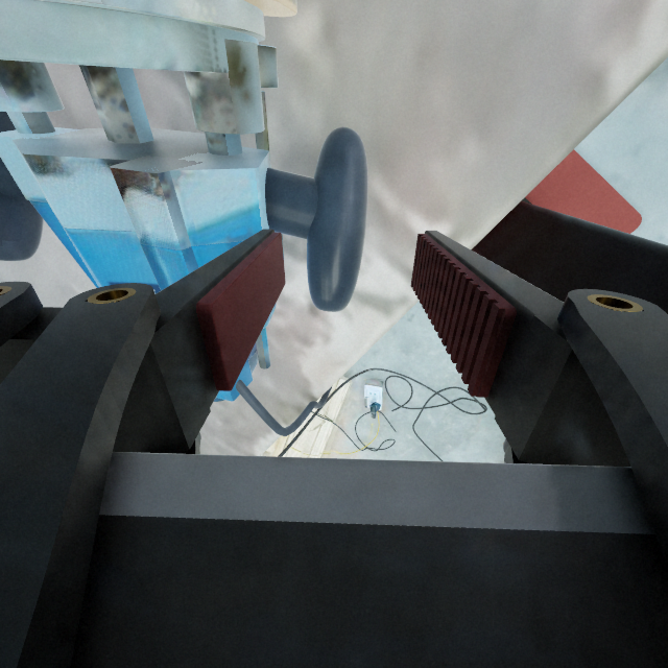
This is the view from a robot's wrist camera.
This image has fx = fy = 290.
How far away is the dark grey power cord located at <264, 413> from the hand's fingertips in metres?
Approximately 0.173 metres
Ignoring left-right and up-down, how far ahead of the fingers along the gripper's axis is the surface at <144, 27> in metres?
Approximately 0.019 metres
Fingertips to the surface at <325, 214>: how far in metres?
Approximately 0.046 metres
Sideways move to line up with the surface at <169, 211>, please. Use metres.
Left by 0.082 metres
